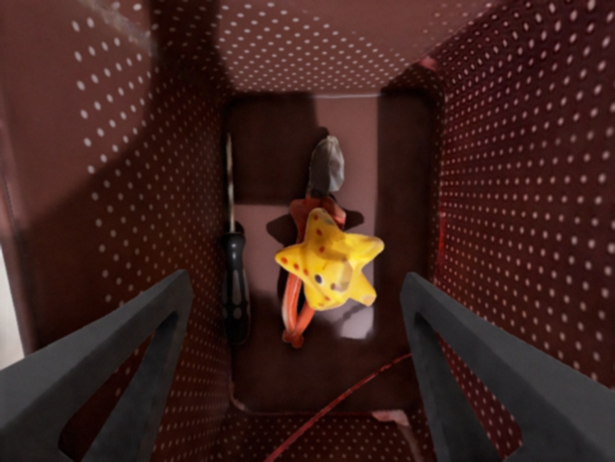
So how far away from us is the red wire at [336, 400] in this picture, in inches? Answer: 7.4 in.
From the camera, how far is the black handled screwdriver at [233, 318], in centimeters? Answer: 20.9 cm.
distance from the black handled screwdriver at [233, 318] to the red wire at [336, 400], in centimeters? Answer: 9.1 cm.
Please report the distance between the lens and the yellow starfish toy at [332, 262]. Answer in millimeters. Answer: 172 mm.
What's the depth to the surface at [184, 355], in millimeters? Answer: 158 mm.
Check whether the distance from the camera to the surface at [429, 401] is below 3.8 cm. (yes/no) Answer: No.
